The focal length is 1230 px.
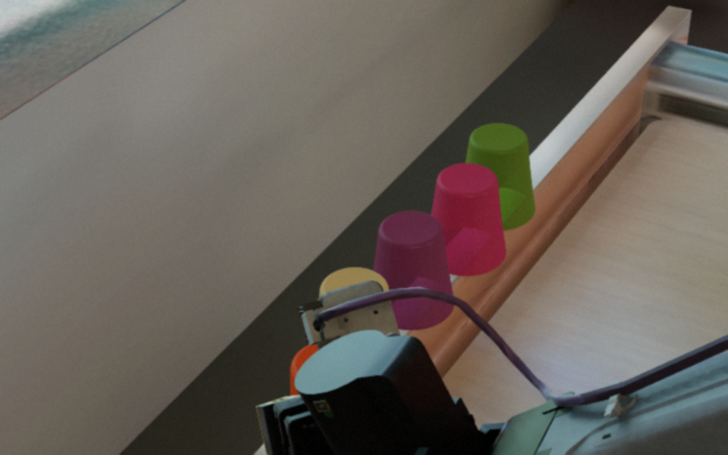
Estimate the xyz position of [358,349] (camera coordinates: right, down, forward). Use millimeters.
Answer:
(-3, 67, 673)

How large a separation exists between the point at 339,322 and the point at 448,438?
0.127 metres

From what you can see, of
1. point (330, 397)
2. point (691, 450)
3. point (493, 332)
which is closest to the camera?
point (691, 450)

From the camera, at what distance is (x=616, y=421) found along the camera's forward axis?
591mm

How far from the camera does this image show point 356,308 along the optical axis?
71.6cm

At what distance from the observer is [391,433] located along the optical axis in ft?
2.155

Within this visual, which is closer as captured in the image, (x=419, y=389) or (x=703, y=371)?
(x=703, y=371)

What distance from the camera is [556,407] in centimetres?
64.6

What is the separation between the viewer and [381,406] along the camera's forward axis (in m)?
0.648

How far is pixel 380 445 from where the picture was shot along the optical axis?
0.658 meters

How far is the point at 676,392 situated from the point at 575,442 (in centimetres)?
5.9

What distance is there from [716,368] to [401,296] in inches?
8.10

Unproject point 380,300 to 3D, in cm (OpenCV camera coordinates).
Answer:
(1.0, 4.2, 71.1)

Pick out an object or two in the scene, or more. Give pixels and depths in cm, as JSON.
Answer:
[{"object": "magenta plastic cup", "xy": [459, 185], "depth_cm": 111.5}]

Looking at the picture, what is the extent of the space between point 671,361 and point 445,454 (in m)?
0.144

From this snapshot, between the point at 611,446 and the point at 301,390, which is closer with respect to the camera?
the point at 611,446

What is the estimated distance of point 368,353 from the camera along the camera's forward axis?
66.3cm

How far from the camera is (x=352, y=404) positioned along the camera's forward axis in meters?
0.648
